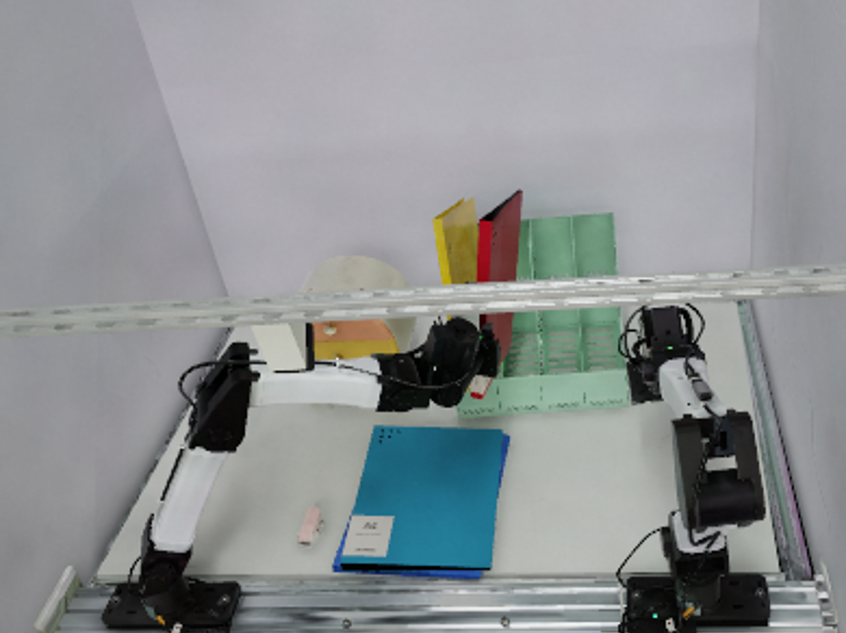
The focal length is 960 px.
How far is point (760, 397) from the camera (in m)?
1.78
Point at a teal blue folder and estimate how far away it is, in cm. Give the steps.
Pixel: (450, 495)
Edge pixels: (356, 496), (496, 505)
Size in the image = √((496 - 356)² + (505 - 496)²) = 140 px
Actual size ≈ 23.7 cm
Depth = focal length × actual size / size in the image = 960 × 23.7 / 140 = 162.5 cm
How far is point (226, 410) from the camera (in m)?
1.27
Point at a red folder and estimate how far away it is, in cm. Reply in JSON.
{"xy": [497, 259], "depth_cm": 157.7}
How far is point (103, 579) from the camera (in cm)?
157.0
